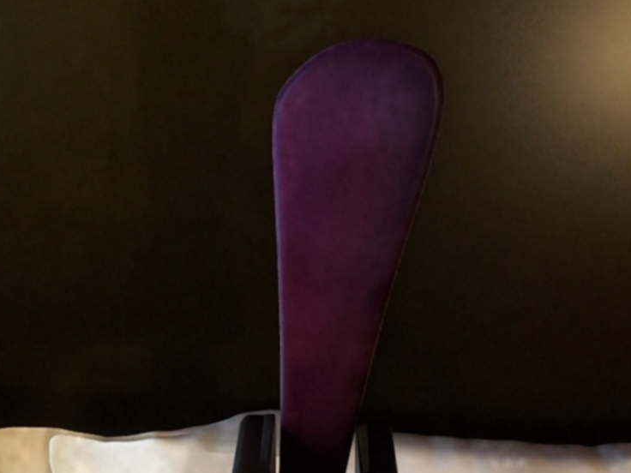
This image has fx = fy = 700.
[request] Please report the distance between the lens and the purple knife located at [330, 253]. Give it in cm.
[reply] about 11.3 centimetres
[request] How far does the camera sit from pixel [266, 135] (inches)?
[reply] about 6.4 inches
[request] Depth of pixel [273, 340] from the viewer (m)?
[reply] about 0.184 metres
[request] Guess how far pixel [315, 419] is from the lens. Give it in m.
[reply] about 0.125 metres
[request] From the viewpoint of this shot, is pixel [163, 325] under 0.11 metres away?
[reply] no
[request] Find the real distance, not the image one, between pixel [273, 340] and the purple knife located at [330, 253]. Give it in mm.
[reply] about 76 millimetres
